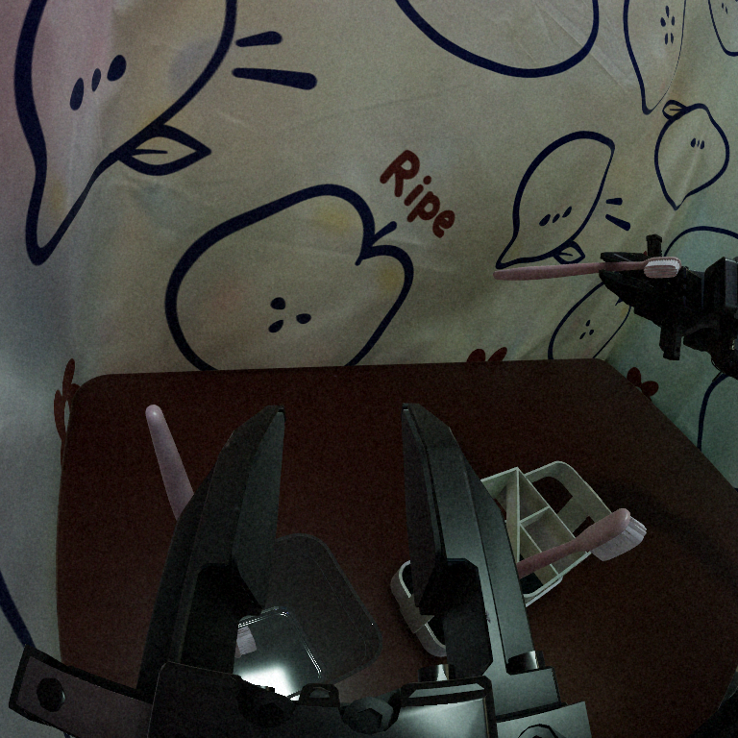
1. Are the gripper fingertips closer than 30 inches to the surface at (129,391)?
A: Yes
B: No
A
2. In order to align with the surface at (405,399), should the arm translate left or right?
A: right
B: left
A
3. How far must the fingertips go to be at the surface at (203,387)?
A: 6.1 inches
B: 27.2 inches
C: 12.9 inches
C
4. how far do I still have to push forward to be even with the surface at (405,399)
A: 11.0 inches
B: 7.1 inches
A
